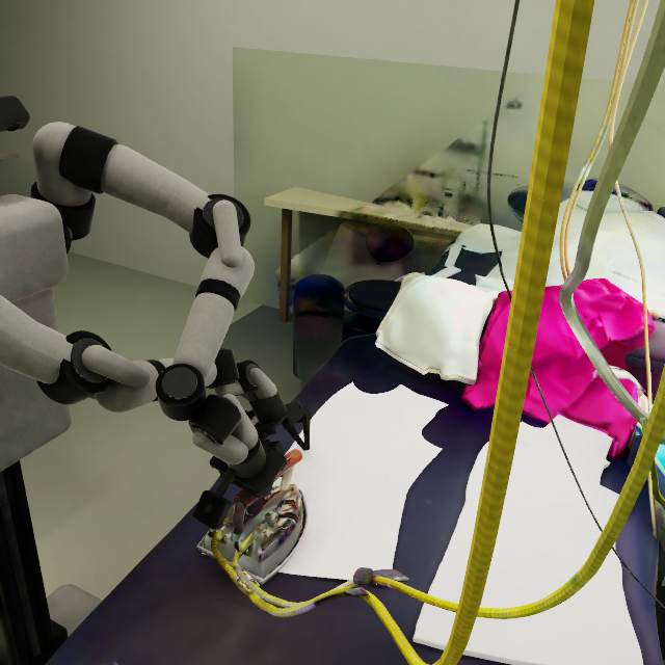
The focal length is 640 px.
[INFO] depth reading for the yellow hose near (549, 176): 19 centimetres
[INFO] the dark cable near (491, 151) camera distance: 55 centimetres
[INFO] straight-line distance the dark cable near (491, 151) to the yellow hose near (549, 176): 38 centimetres
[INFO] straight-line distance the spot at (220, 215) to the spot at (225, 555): 53 centimetres
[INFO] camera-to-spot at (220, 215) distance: 95 centimetres
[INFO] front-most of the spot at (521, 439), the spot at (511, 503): the spot at (511, 503)
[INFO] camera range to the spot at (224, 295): 92 centimetres
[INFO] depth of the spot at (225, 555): 100 centimetres
